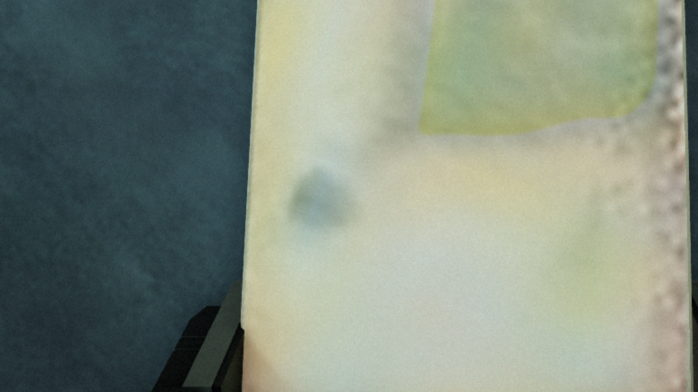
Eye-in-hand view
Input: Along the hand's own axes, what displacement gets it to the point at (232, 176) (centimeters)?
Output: left by 5.7, up by 2.0 and forward by 2.3
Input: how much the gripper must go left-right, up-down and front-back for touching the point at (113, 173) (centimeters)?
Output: left by 8.6, up by 2.1 and forward by 2.4
